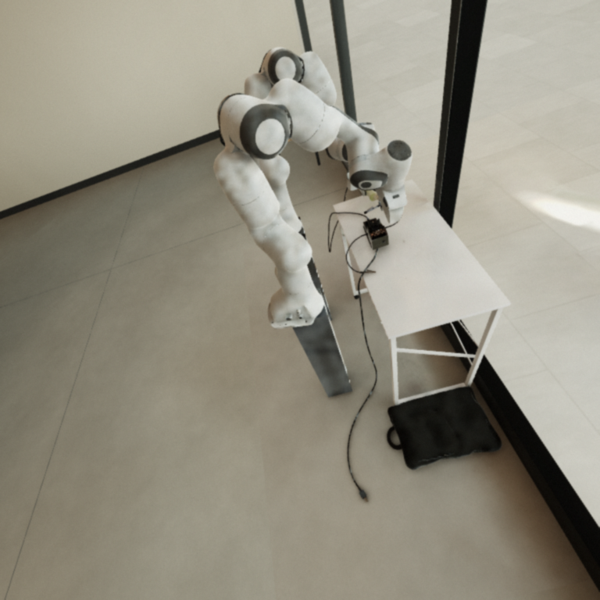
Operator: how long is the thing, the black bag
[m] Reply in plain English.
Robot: Around 0.46 metres, longest side.
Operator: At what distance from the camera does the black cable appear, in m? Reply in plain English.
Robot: Somewhere near 1.40 metres.
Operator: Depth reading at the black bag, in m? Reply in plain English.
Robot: Approximately 1.38 metres.
